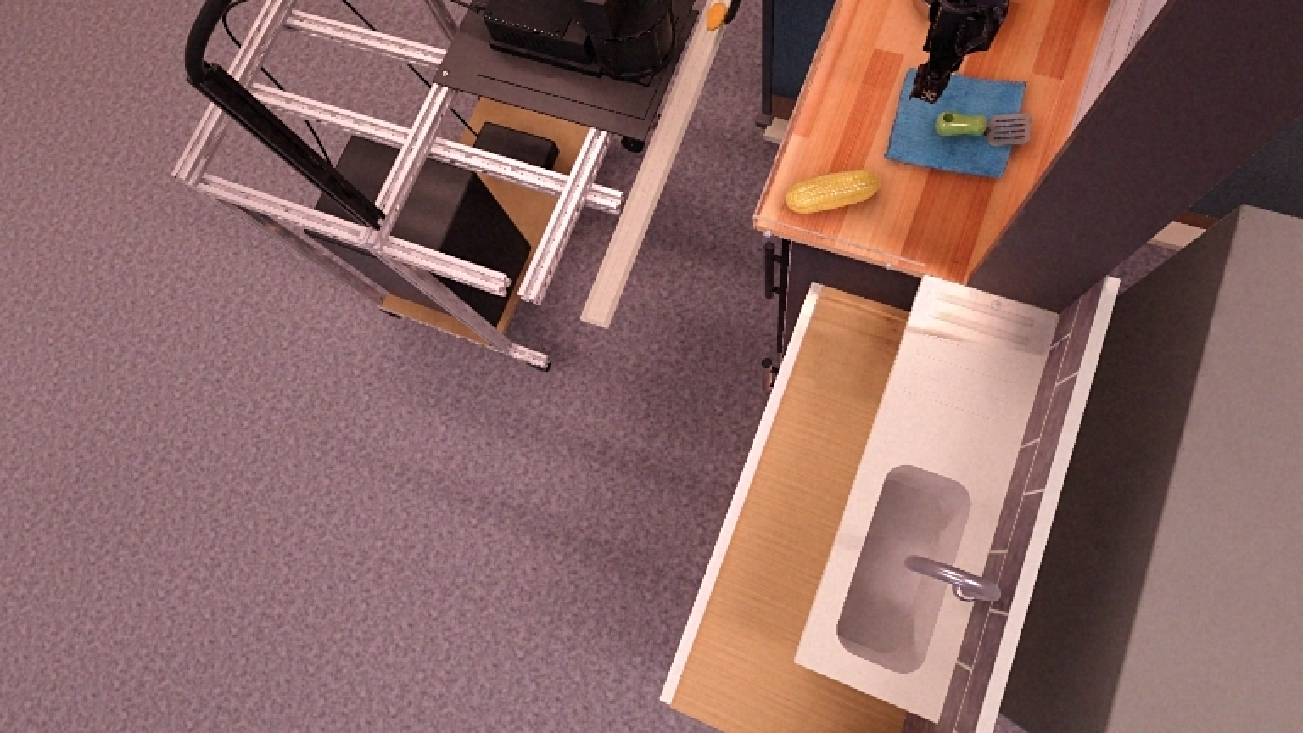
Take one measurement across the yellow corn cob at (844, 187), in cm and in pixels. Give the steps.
True size ≈ 8.9 cm
Edges: (787, 202), (880, 179)
Apparent size = sqrt((880 - 787)^2 + (202 - 179)^2) = 96 px
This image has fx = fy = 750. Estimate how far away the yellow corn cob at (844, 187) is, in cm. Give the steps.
Distance from the camera = focal length * true size / apparent size = 750 * 8.9 / 96 = 69.5 cm
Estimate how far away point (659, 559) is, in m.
1.198
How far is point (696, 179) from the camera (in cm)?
135.1
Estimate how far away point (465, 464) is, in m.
1.285
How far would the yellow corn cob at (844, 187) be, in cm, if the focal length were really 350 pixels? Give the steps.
Distance from the camera = focal length * true size / apparent size = 350 * 8.9 / 96 = 32.4 cm
